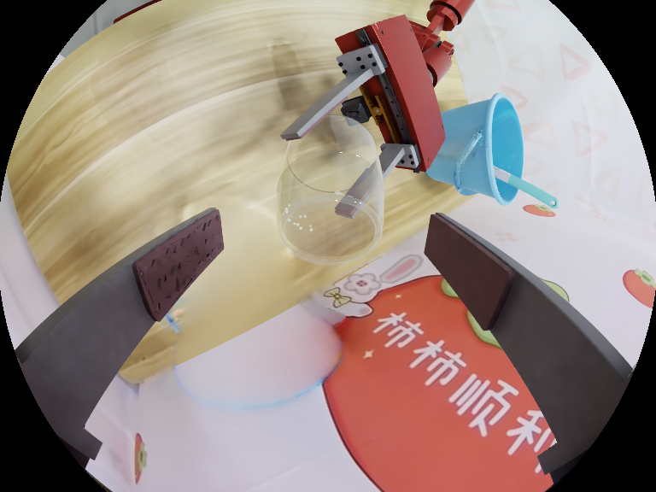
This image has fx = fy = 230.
How far is the clear glass tumbler near x=335, y=161 from me, looking through this camera, in cm?
About 11.0 cm from the camera.
Compare the point at x=395, y=48 with the sponge brush near x=505, y=174: which one is closer to the camera?
Should be the point at x=395, y=48.
Straight-line distance, the sponge brush near x=505, y=174 to the clear glass tumbler near x=335, y=161, in cm?
Approximately 41.9 cm.
Please compute the straight-line distance between the point at x=470, y=120 and the point at x=395, y=48. [cm]
Roughly 21.7 cm.
